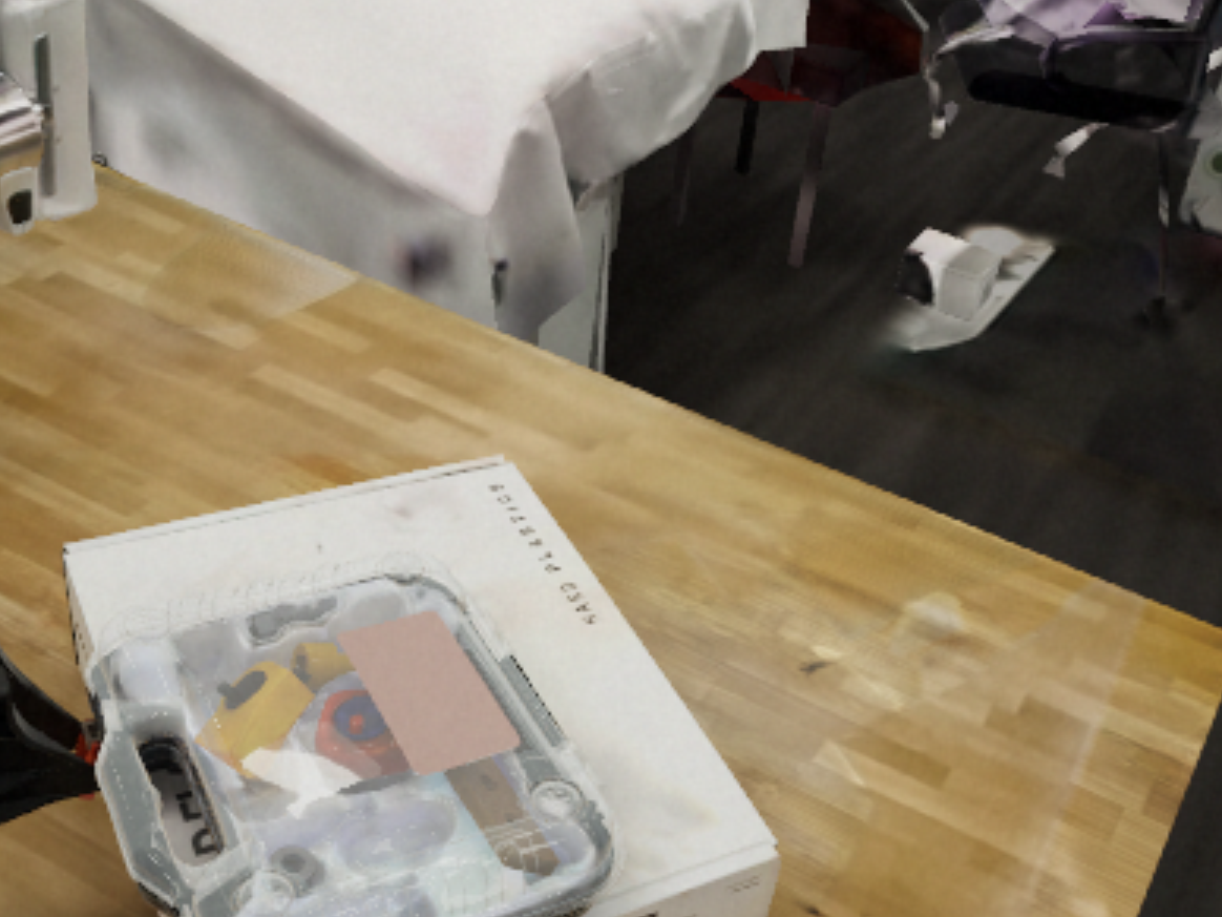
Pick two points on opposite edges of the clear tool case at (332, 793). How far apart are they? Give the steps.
Actual size ≈ 24.9 cm
Edge pixels: (120, 841), (575, 740)
Size in pixels = √((575 − 120)² + (841 − 740)²) = 466 px
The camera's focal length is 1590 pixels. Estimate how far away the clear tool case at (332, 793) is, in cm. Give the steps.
Depth = focal length × actual size ÷ size in pixels = 1590 × 24.9 ÷ 466 = 85.0 cm
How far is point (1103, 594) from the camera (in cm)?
136.3
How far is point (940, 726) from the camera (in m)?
1.208
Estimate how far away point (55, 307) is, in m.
1.513
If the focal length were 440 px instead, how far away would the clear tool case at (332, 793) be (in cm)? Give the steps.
Depth = focal length × actual size ÷ size in pixels = 440 × 24.9 ÷ 466 = 23.5 cm
